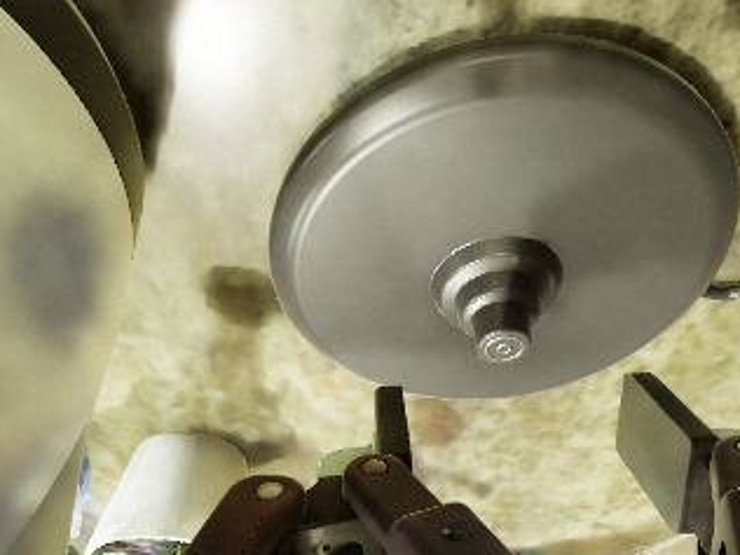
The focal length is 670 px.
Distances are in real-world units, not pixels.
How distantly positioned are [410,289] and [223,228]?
2.71 inches

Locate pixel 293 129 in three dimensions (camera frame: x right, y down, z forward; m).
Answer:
(-0.023, -0.041, 0.218)

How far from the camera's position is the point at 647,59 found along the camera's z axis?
19.7 centimetres

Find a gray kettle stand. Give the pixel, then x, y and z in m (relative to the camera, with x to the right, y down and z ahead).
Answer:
(464,277), at (0.032, 0.003, 0.231)

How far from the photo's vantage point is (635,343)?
0.872 feet

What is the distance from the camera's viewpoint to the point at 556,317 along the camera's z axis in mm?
255

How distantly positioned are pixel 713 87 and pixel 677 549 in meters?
0.347

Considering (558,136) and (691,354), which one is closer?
(558,136)

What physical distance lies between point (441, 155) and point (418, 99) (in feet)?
0.058

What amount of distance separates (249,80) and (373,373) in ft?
0.409

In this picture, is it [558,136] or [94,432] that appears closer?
[558,136]

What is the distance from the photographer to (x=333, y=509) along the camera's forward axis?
11.3cm

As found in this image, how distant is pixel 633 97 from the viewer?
195 mm

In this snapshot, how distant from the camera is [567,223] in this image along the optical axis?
22.4 cm

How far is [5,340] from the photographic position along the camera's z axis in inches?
4.99

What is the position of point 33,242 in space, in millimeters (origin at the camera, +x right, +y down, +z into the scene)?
(-67, -5, 139)

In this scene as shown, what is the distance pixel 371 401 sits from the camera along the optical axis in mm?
321
